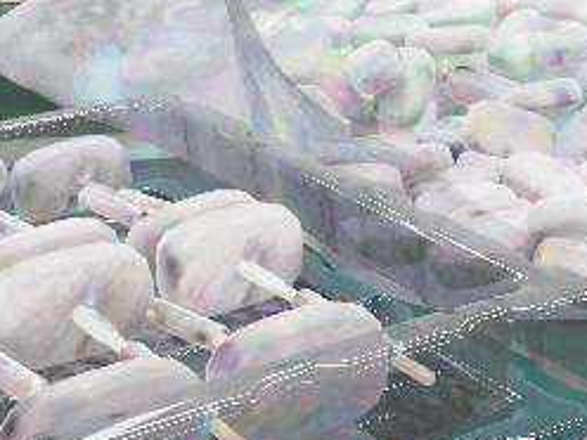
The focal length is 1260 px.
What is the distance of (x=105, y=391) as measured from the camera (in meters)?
0.201

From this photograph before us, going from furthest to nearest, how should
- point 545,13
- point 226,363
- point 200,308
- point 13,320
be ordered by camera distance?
1. point 545,13
2. point 200,308
3. point 13,320
4. point 226,363

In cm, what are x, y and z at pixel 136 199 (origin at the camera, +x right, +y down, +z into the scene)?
(-4.1, -0.5, 33.1)

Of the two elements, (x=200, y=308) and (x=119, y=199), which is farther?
(x=119, y=199)

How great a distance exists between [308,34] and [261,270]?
25.9 centimetres

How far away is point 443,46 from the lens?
0.505m

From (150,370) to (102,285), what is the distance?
0.057 metres

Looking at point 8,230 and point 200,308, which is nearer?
point 200,308

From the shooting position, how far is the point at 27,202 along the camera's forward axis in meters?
0.350

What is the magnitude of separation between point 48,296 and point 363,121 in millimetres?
281

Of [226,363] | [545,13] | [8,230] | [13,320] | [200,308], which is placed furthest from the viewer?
[545,13]

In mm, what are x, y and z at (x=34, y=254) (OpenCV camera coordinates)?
(-55, 7, 273)

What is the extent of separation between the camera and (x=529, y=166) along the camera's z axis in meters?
0.412

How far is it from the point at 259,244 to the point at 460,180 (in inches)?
6.22

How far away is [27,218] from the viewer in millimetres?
353

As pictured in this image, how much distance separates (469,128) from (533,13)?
0.097 meters

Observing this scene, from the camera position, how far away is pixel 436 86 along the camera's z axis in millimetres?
520

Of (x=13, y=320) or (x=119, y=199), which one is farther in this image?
(x=119, y=199)

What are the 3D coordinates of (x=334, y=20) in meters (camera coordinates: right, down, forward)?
(0.018, -0.086, 0.539)

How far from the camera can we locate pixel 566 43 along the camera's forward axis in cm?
48.4

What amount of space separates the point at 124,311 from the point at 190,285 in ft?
0.053

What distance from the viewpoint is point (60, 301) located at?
0.256 metres

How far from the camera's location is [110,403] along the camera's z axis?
0.661 ft
